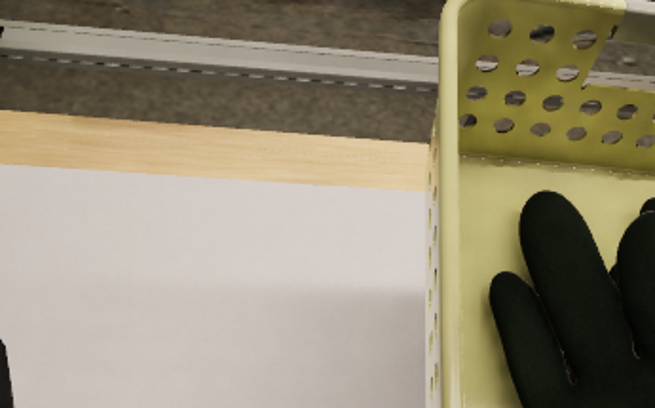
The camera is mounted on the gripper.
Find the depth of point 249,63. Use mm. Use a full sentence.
Looking through the camera, point 249,63 is about 1220 mm away.
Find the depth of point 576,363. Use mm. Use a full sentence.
Looking through the camera, point 576,363 is about 215 mm away.
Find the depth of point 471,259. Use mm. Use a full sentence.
Looking through the camera, point 471,259 is about 252 mm away.
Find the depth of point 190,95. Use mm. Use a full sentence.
Looking through the camera, point 190,95 is about 1226 mm away.
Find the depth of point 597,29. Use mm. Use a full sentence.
Looking through the camera, point 597,29 is about 220 mm away.
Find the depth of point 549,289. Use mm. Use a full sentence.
Looking through the camera, point 549,289 is about 231 mm away.
